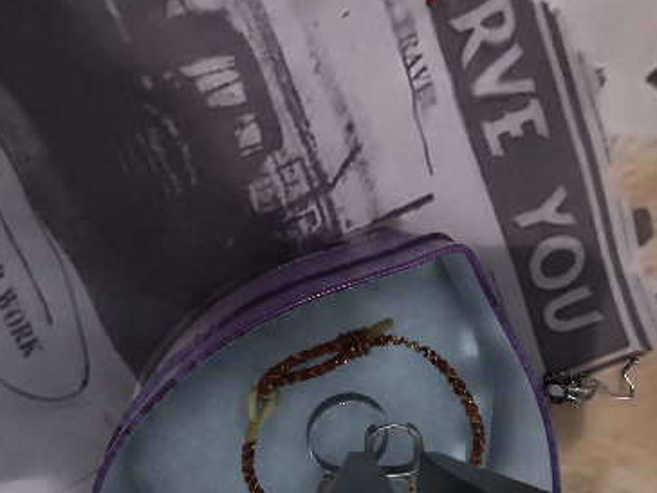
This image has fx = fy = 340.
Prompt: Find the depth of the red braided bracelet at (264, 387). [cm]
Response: 7.6 cm.

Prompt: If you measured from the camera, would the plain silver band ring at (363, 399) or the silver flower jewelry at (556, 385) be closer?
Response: The plain silver band ring.

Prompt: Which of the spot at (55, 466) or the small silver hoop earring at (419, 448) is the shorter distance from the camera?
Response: The small silver hoop earring at (419, 448).

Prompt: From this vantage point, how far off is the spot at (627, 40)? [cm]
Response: 9.7 cm.

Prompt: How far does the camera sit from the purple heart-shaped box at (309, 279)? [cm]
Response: 7.4 cm.

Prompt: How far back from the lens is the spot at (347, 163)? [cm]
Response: 9.5 cm.

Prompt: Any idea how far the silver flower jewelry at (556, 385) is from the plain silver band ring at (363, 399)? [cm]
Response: 6.8 cm.

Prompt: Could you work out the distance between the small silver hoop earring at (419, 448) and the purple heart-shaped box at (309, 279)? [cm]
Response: 3.7 cm.

